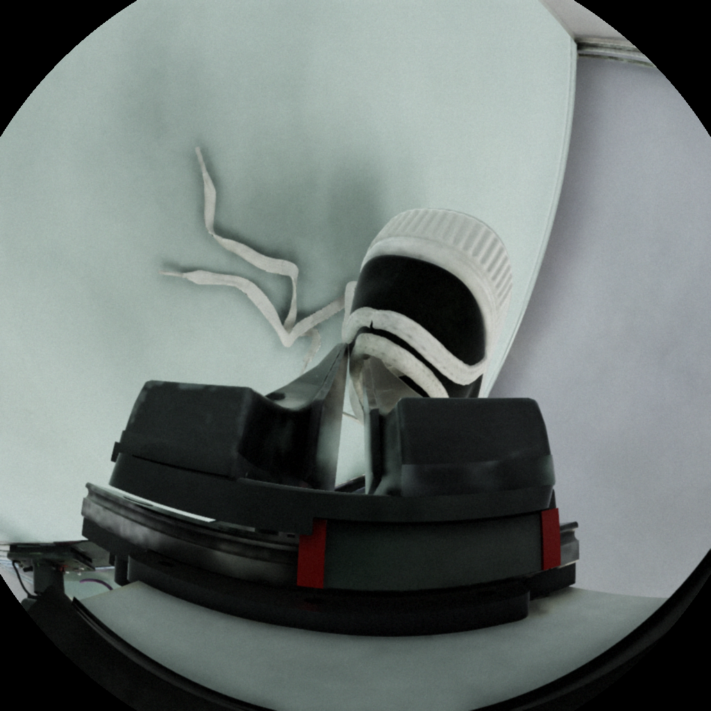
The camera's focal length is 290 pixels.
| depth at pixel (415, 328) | 92 millimeters |
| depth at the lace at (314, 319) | 221 millimeters |
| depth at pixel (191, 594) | 20 millimeters |
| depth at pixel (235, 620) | 18 millimeters |
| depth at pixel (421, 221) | 119 millimeters |
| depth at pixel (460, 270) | 103 millimeters |
